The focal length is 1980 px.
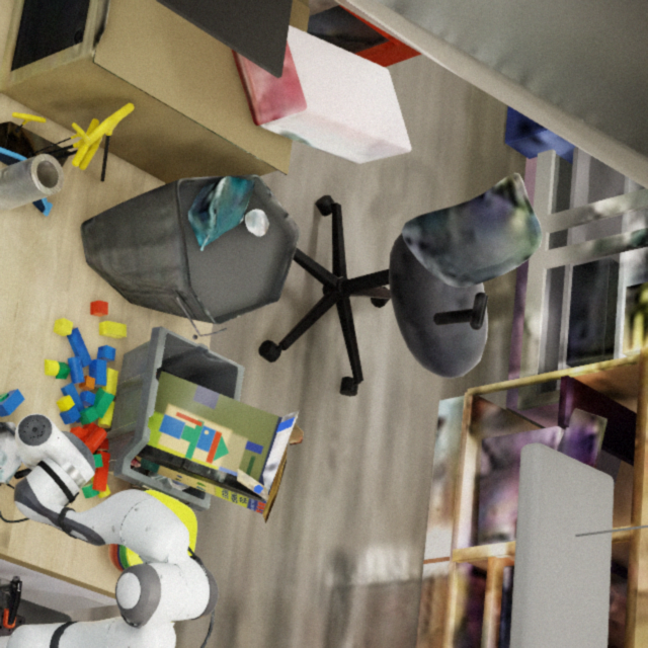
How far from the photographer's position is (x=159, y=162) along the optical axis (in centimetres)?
472.0

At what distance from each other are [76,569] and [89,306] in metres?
0.610

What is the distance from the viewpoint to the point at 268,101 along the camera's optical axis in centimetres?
455.3

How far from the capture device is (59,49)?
4353mm

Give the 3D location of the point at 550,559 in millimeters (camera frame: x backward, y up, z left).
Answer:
(-3250, -386, -371)

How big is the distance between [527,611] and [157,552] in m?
0.870

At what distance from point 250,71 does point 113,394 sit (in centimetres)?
80.7

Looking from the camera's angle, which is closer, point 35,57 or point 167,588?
point 167,588

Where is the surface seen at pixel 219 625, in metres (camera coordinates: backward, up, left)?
(-5.913, -0.899, 0.313)

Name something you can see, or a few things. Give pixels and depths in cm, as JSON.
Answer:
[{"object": "white rectangular container", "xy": [359, 112], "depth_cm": 461.2}, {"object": "gray cylinder", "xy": [14, 177], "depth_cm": 433.7}, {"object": "dark grey bin", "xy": [244, 254], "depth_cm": 458.0}, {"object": "teal cloth", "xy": [218, 219], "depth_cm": 444.7}, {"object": "blue block", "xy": [78, 340], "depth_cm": 450.4}]

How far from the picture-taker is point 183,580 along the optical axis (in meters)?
3.760

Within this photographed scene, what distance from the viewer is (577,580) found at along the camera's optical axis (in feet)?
10.812

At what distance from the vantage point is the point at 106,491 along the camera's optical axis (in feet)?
14.652

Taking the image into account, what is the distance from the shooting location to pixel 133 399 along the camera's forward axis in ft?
14.796

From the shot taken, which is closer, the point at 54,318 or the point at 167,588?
the point at 167,588

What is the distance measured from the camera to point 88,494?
14.575 ft

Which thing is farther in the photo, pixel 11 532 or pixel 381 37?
pixel 381 37

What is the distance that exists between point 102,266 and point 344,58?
742 mm
